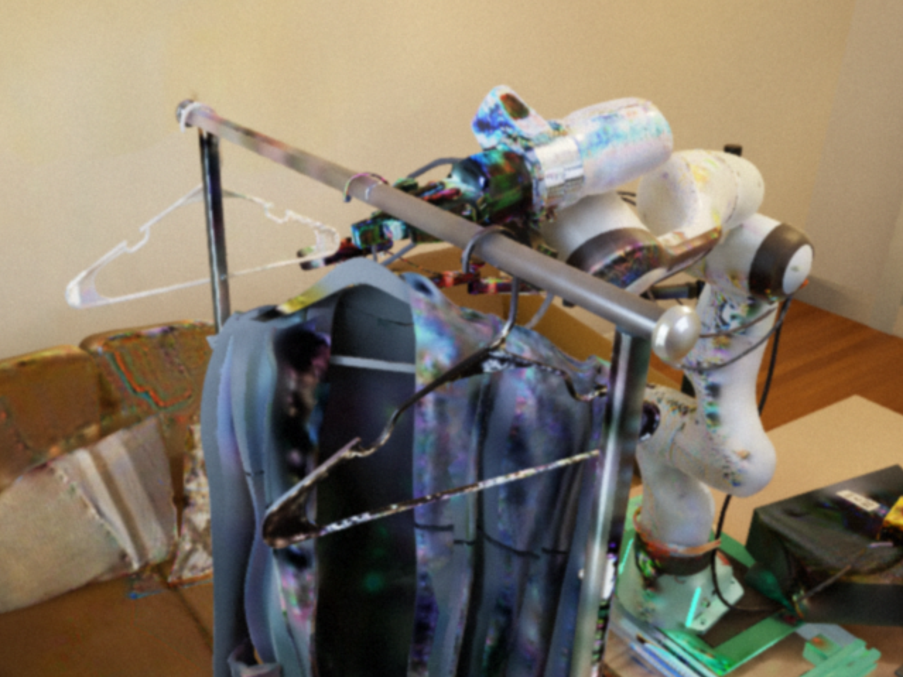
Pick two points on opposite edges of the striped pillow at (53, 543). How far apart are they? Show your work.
Real size ≈ 29.1 cm
Endpoints: (22, 473), (74, 590)
Size in pixels = √((74 − 22)² + (590 − 473)²) = 128 px
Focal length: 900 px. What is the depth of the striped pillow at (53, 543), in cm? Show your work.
Distance from the camera = focal length × real size / size in pixels = 900 × 29.1 / 128 = 204.6 cm
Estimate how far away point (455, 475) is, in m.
0.871
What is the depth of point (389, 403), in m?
0.942
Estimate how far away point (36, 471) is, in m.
2.066
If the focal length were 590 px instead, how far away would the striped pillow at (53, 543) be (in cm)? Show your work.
Distance from the camera = focal length × real size / size in pixels = 590 × 29.1 / 128 = 134.1 cm
